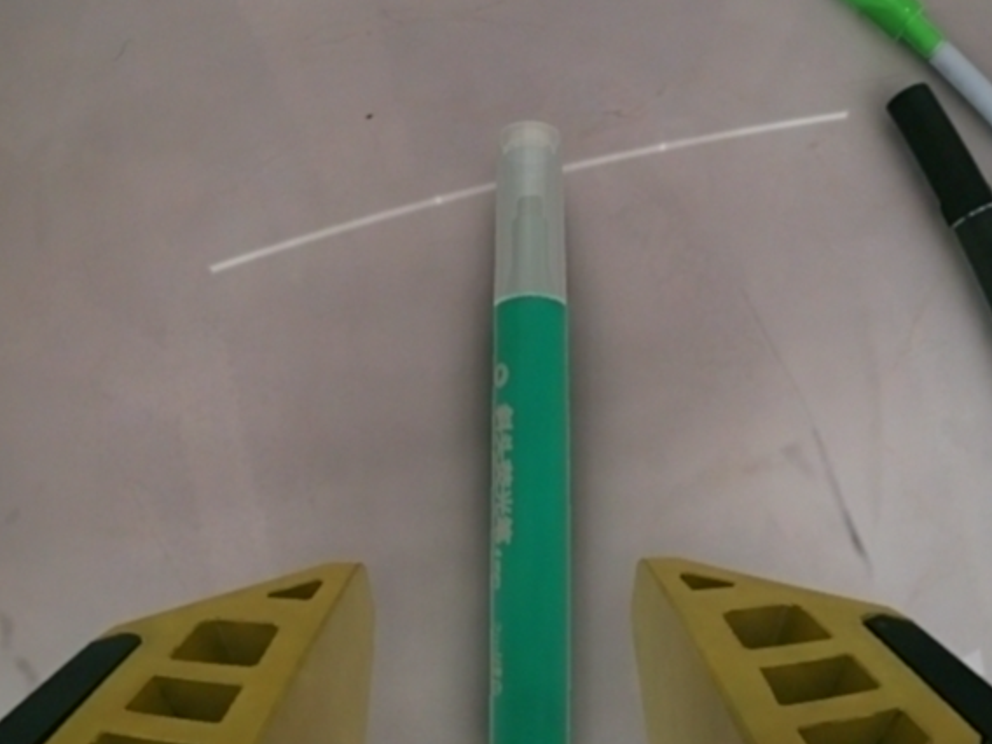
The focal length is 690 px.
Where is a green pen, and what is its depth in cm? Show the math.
Pixel: (533, 355)
Edge pixels: (492, 544), (568, 544)
Size in the image = 568 − 492 = 76 px
True size ≈ 1.5 cm
Distance = focal length × true size ÷ size in the image = 690 × 1.5 ÷ 76 = 13.6 cm
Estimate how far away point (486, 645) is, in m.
0.135
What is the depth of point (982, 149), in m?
0.163
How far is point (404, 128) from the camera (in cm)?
16.0
